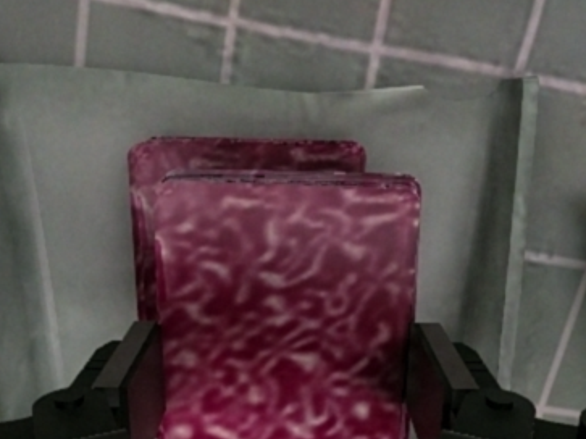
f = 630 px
Depth of point (39, 326) from the viewer?
A) 33.3 centimetres
B) 17.9 centimetres
C) 61.7 centimetres
D) 114.5 centimetres
B)
Depth of point (460, 57) from the viewer?
A) 16.7 centimetres
B) 11.6 centimetres
A)
Depth of point (23, 91) from the viewer?
A) 16.9 centimetres
B) 46.6 centimetres
C) 28.1 centimetres
D) 77.3 centimetres
A)
Depth of point (7, 129) from the viewer?
A) 16.9 centimetres
B) 28.7 centimetres
A)
Depth of point (488, 92) from the viewer?
A) 34.5 centimetres
B) 17.0 centimetres
B)
Depth of point (213, 18) from the viewer?
A) 27.6 centimetres
B) 16.9 centimetres
B)
